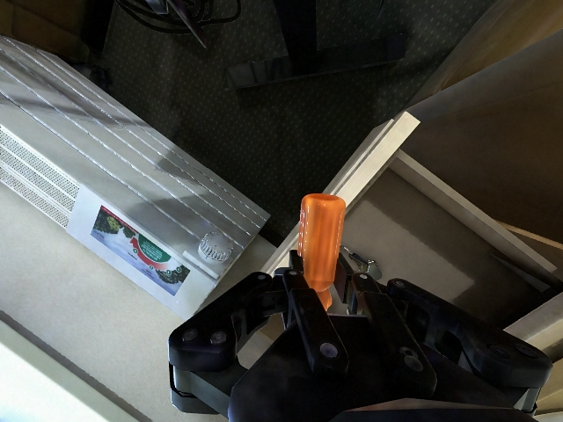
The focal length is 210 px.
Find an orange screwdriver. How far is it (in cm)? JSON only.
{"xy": [329, 215], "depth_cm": 13.2}
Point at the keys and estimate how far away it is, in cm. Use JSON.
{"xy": [366, 265], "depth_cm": 36.3}
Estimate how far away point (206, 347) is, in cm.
6.8
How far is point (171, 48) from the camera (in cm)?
85.0
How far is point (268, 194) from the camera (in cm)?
93.2
